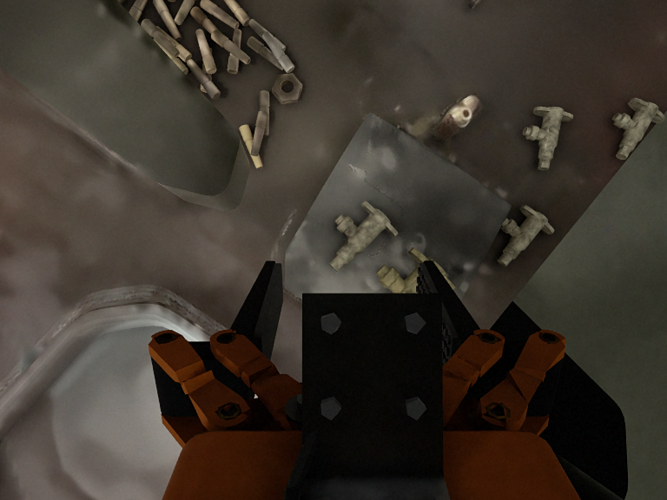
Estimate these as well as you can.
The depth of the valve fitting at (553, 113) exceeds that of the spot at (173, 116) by 8.4 centimetres.
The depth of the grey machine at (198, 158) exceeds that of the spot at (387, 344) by 18.9 centimetres.
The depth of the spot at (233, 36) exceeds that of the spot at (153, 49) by 7.1 centimetres.
